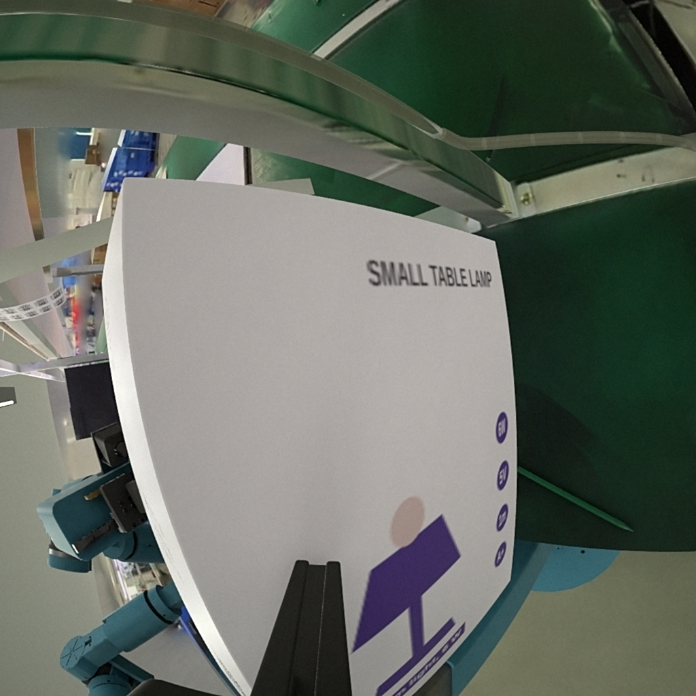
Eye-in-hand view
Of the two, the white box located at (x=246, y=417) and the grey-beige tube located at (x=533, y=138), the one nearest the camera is the white box.
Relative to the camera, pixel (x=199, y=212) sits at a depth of 8.1cm.
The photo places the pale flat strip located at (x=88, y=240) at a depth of 31.3cm.
